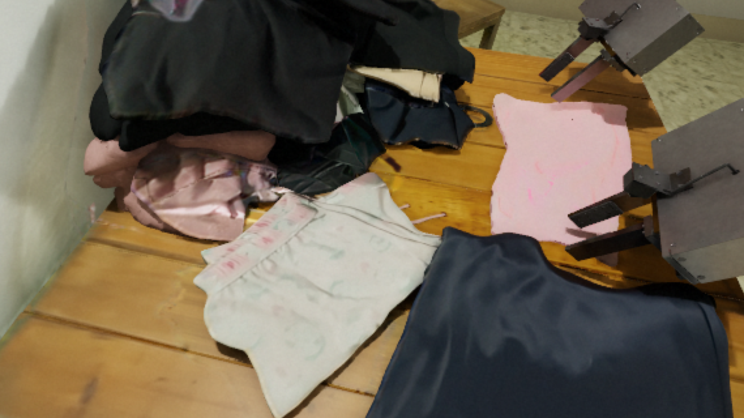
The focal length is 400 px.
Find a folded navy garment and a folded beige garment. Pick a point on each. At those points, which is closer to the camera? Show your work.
Folded navy garment: pixel (558, 367), depth: about 35.7 cm
Folded beige garment: pixel (413, 82), depth: about 58.0 cm
Compare the depths: 35.7 < 58.0
Answer: folded navy garment
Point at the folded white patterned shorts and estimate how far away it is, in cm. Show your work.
Position in the image: (303, 265)
Opposite edges: (229, 346), (391, 197)
Apparent size = sqrt((391 - 229)^2 + (346 - 197)^2) = 220 px
Physical size: about 26.1 cm
Depth = focal length * physical size / apparent size = 400 * 26.1 / 220 = 47.5 cm
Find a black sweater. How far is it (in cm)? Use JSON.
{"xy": [219, 16], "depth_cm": 41.3}
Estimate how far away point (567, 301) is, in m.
0.40
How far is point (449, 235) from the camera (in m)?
0.46
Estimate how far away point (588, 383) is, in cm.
34.9
